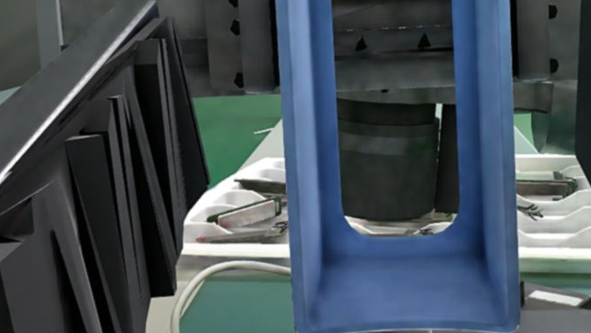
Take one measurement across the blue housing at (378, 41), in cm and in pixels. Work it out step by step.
Real span ≈ 2.6 cm
Edge pixels: (278, 45), (510, 37)
Apparent span = √((510 - 278)² + (45 - 37)²) = 232 px
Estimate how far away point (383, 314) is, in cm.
10.4
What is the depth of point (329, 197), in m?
0.12
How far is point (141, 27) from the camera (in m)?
0.08
